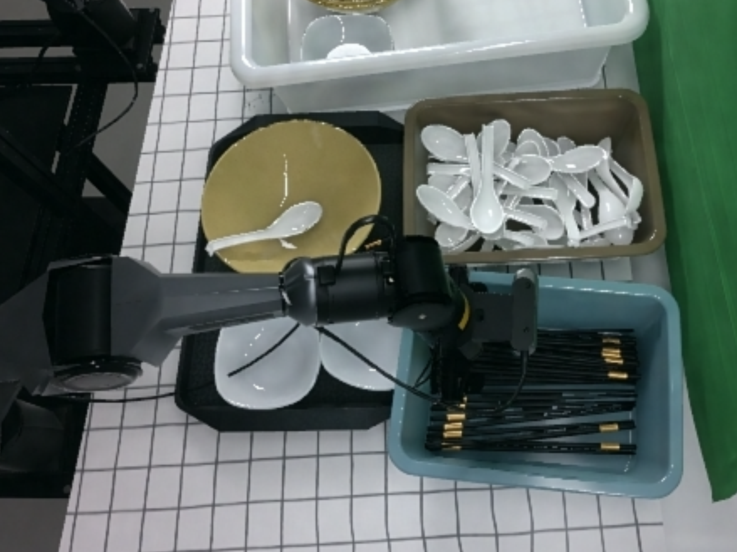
Query: How much more remote from the camera is point 289,37 than the piled spoon at pixel 440,138? Round it.
Result: 6 in
Query: Report the depth value at point 494,536. Round it.
Result: 31 in
Query: Depth estimate for point 165,138, please. Round it.
Result: 41 in
Query: Depth of point 491,9 from the viewer? Round it.
Result: 41 in
Query: Looking at this photo, what's the depth of point 596,510? Round it.
Result: 31 in
Query: Range to point 484,148? Round it.
Result: 34 in
